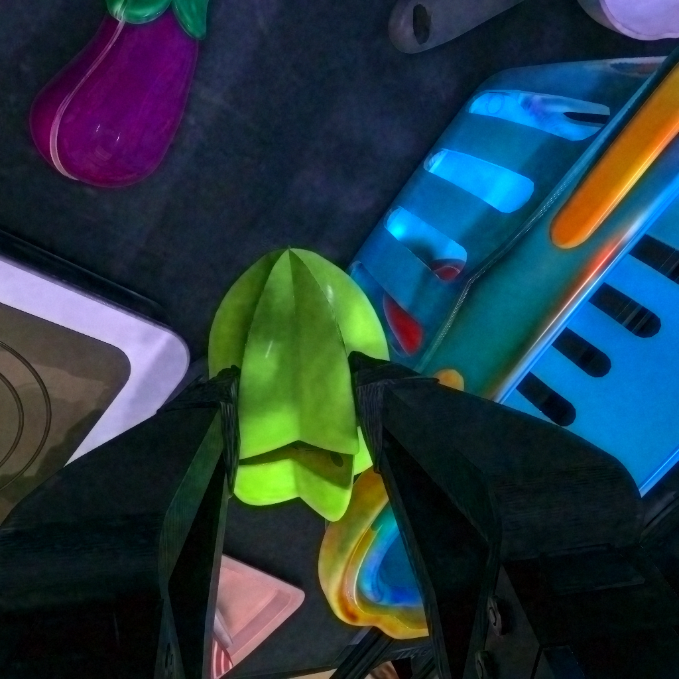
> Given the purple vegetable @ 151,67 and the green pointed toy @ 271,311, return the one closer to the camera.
The green pointed toy
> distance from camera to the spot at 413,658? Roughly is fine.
26 inches
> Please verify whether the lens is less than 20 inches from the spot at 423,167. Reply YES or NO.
YES
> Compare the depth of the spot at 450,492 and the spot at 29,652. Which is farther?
The spot at 450,492
